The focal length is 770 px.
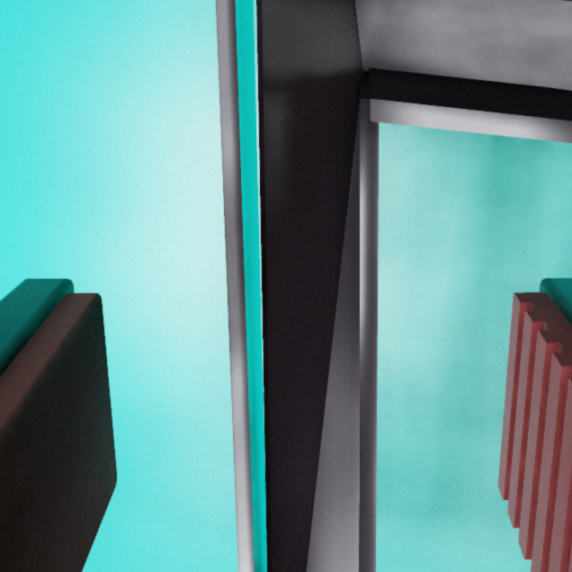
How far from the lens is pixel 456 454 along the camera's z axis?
0.423 ft

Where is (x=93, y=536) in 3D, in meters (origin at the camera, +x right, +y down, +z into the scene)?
(-0.017, 0.023, 0.073)

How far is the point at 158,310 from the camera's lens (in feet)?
0.442

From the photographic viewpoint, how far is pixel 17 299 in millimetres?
69

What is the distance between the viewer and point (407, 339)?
12.2cm

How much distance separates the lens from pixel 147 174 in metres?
0.124

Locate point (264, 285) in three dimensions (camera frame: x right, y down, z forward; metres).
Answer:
(-0.002, 0.000, 0.066)

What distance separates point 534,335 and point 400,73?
2.5 centimetres

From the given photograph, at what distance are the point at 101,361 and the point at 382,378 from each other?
0.207ft

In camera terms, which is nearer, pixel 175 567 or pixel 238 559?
pixel 238 559

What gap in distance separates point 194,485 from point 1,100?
0.078 meters

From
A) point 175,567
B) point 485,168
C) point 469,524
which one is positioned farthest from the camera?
point 175,567

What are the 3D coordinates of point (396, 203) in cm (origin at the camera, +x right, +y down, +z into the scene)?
(1.6, -1.2, 11.3)

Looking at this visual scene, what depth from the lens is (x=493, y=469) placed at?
12.8 cm

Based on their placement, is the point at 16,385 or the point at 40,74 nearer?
the point at 16,385

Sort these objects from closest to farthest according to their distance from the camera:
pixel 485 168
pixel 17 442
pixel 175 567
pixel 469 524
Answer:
pixel 17 442 → pixel 485 168 → pixel 469 524 → pixel 175 567

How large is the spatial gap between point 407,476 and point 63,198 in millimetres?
75

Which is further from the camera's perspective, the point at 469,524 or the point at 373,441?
the point at 469,524

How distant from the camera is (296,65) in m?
0.060

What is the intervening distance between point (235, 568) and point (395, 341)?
0.206 feet

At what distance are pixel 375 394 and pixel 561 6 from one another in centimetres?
3.6

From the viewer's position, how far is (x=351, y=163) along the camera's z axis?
0.216 ft

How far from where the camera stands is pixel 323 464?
75 millimetres
